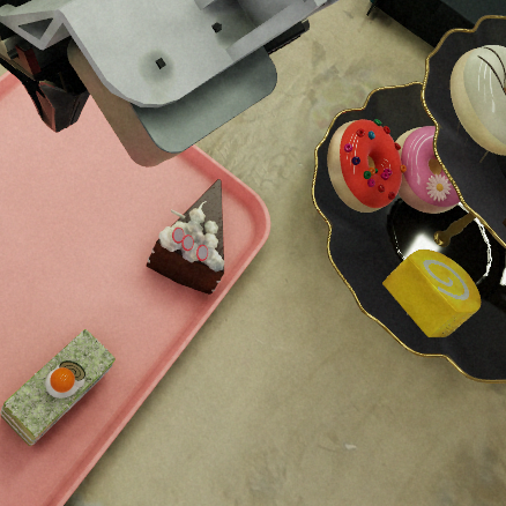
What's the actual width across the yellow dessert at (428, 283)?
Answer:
Approximately 5.7 cm.
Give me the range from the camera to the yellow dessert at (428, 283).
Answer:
49.8 cm, roughly.
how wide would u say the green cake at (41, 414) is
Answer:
About 2.9 cm.
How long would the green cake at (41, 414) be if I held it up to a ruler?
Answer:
About 6.8 cm, I think.
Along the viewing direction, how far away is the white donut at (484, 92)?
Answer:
Approximately 43.8 cm.
